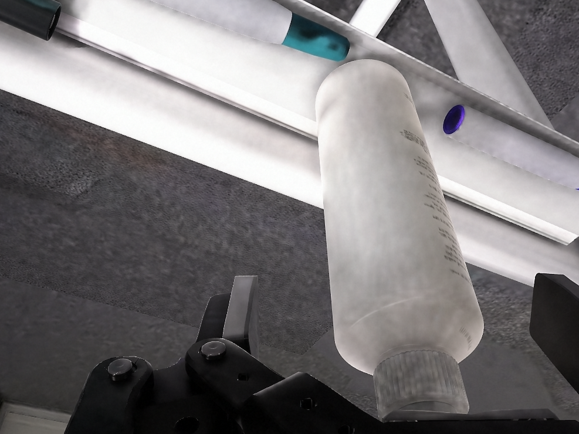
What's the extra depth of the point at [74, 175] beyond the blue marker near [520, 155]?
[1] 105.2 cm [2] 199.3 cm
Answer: [1] 105.2 cm
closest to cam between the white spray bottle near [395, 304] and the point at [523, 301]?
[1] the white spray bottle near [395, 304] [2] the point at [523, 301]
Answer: [1] the white spray bottle near [395, 304]
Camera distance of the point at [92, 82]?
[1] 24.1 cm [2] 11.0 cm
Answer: [1] 24.1 cm
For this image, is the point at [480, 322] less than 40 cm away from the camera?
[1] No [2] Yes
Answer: [2] Yes
